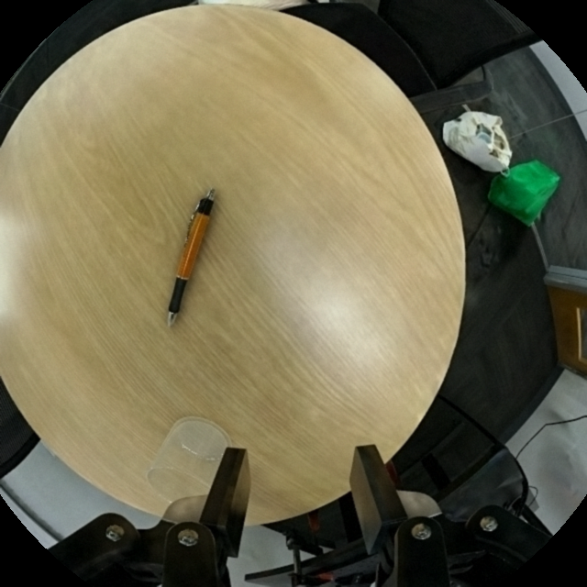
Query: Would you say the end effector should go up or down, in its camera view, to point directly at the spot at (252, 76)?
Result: Go up to aim at the spot at (252, 76).
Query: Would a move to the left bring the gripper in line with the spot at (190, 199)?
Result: Yep
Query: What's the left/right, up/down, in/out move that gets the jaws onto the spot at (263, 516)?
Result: Estimate: 5.5 cm left, 33.9 cm down and 19.8 cm forward.
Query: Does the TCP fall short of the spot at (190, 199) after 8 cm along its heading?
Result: Yep
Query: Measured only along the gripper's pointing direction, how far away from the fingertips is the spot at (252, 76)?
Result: About 13.0 cm along the axis.
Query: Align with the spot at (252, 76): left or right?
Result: Left!
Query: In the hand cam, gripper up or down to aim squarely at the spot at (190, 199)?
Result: Move the hand up.
